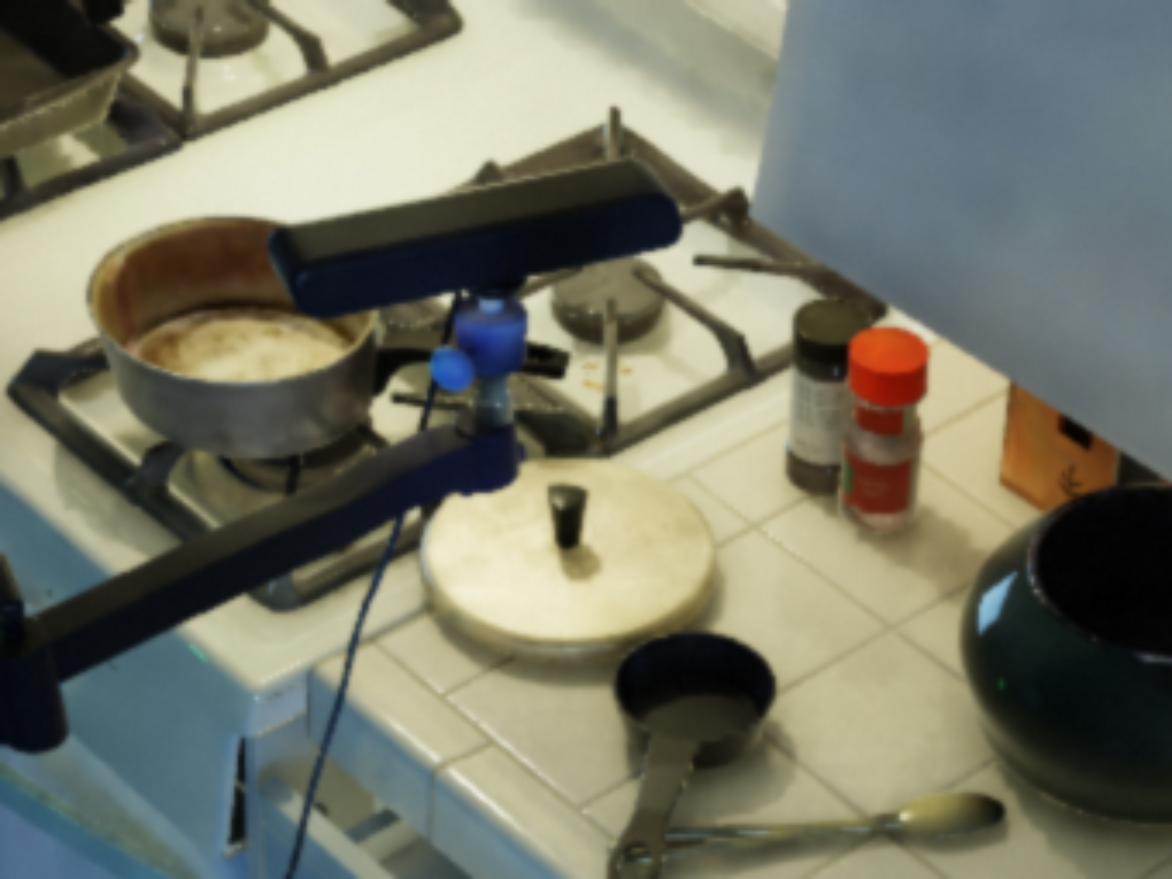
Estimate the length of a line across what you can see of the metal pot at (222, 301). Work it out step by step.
Real span ≈ 17.6 cm
Opposite edges: (110, 251), (358, 423)
Span in pixels = √((358 − 110)² + (423 − 251)²) = 302 px
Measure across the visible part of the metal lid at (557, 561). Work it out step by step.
Real span ≈ 16.2 cm
Opposite edges: (417, 561), (716, 561)
Span in pixels = 716 − 417 = 299 px
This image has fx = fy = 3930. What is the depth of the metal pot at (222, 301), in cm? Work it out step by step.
Distance = focal length × real span / span in pixels = 3930 × 17.6 / 302 = 229.0 cm
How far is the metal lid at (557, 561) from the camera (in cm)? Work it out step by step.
Distance = focal length × real span / span in pixels = 3930 × 16.2 / 299 = 212.9 cm
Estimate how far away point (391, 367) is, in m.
2.186
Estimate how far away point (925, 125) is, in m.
1.904
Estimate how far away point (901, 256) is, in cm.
195.2
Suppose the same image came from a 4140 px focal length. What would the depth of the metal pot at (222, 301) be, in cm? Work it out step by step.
Distance = focal length × real span / span in pixels = 4140 × 17.6 / 302 = 241.3 cm
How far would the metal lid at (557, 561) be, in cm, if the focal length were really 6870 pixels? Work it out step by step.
Distance = focal length × real span / span in pixels = 6870 × 16.2 / 299 = 372.2 cm
